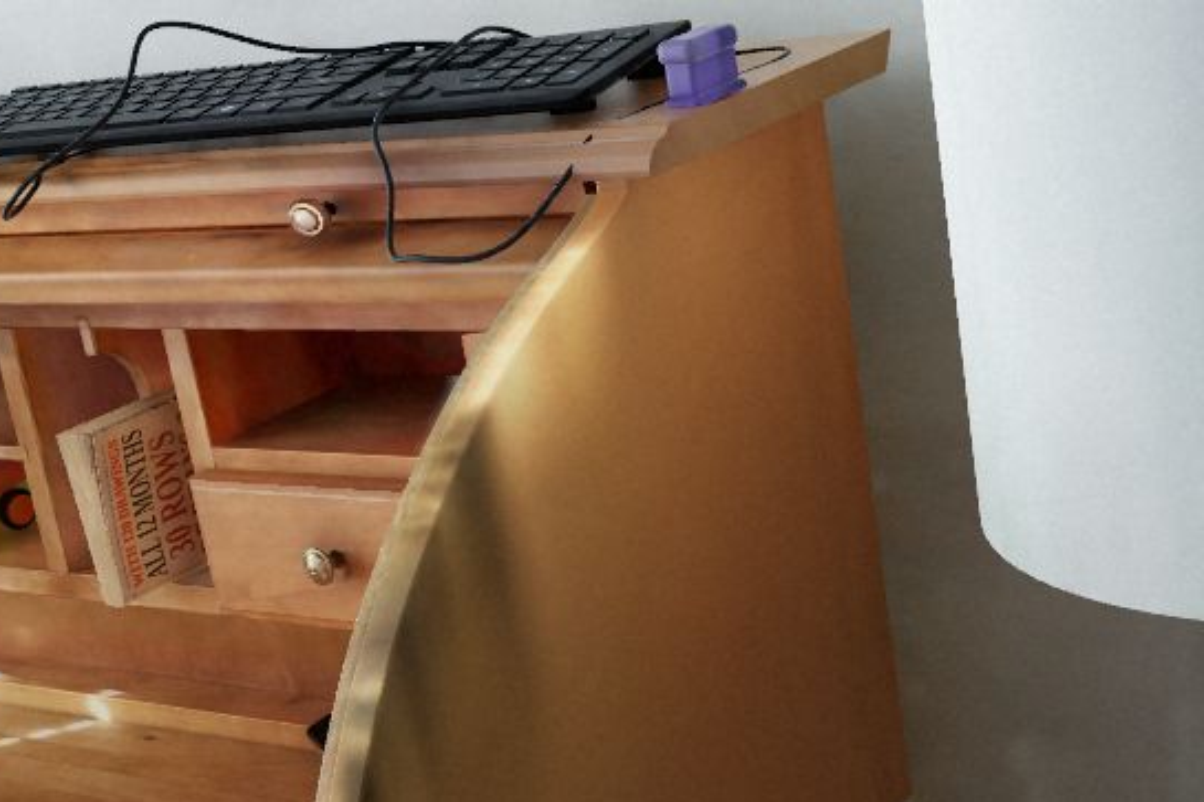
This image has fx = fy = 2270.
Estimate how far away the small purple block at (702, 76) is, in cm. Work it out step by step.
Actual size ≈ 3.5 cm
Endpoints: (694, 29), (707, 103)
Apparent size = √((707 - 694)² + (103 - 29)²) = 75 px
Depth = focal length · actual size / apparent size = 2270 · 3.5 / 75 = 105.9 cm
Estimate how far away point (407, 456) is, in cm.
119.6
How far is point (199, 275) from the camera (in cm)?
114.9
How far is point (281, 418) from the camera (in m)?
1.314
